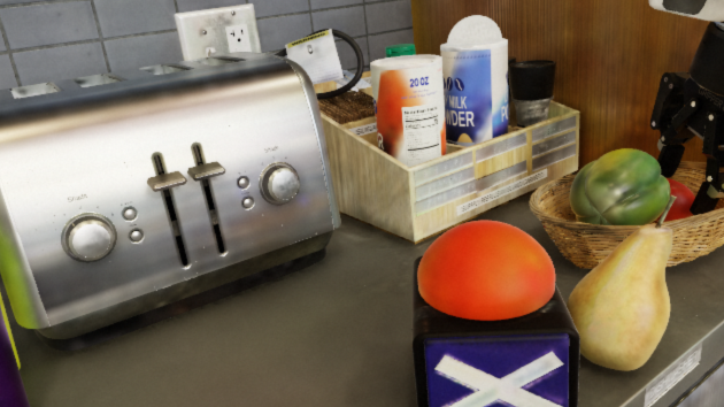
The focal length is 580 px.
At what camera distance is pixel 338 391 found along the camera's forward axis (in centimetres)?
41.4

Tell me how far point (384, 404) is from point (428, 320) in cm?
8.6

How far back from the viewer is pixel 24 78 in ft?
2.15

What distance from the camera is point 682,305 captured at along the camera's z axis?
0.47 meters

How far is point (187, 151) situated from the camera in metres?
0.50

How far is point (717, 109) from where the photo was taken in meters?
0.51

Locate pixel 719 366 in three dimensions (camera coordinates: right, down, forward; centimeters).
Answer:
(28.4, 12.9, 45.8)

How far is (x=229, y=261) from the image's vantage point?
0.53 meters

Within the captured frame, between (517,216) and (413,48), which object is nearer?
(517,216)

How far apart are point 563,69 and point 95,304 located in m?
0.61

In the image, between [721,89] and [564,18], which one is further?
[564,18]

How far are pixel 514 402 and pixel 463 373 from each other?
35 millimetres

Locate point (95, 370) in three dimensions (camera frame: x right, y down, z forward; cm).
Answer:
(-21.6, 13.6, 46.9)

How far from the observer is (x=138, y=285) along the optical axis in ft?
1.62

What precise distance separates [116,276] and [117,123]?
12.7 cm

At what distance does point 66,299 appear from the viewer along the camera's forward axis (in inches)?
18.31

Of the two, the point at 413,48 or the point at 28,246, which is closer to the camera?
the point at 28,246

